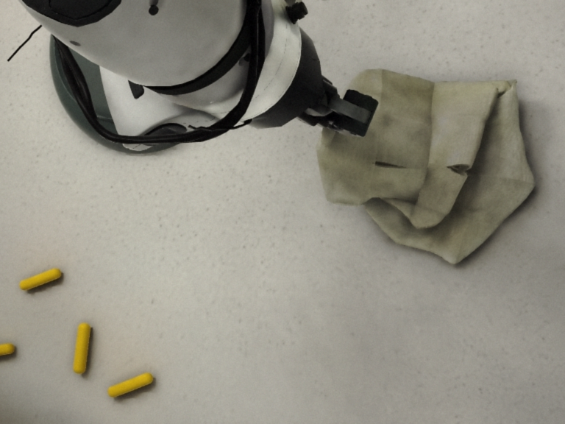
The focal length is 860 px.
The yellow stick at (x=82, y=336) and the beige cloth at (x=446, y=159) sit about 16 inches from each other.
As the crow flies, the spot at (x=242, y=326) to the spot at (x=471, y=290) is 9 inches.
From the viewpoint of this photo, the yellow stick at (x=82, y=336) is 35 inches away.
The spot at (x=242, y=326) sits 32 inches from the camera.
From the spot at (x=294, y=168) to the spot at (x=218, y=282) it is 5 inches.
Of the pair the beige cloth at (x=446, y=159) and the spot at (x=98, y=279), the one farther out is the spot at (x=98, y=279).
